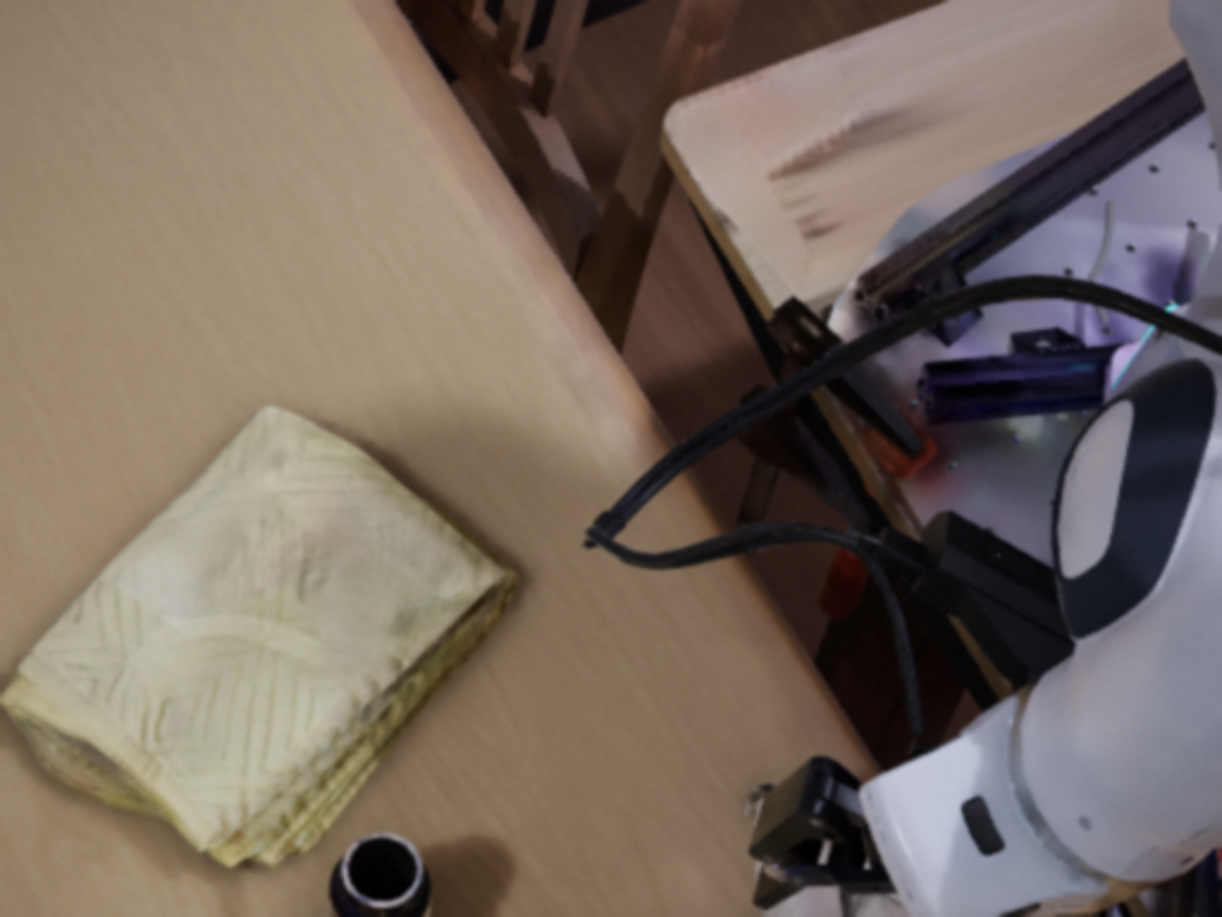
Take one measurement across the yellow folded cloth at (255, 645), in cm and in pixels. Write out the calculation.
True span ~ 21.0 cm
Endpoints: (122, 809), (393, 477)
Span in pixels = sqrt((393 - 122)**2 + (809 - 477)**2) = 429 px
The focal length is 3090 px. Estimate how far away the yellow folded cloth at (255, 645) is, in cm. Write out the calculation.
Distance = focal length * true span / span in pixels = 3090 * 21.0 / 429 = 151.3 cm
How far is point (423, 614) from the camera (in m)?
1.501
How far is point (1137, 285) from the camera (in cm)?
166.8
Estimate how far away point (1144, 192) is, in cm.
170.0
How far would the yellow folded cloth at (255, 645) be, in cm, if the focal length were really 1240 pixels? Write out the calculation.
Distance = focal length * true span / span in pixels = 1240 * 21.0 / 429 = 60.7 cm
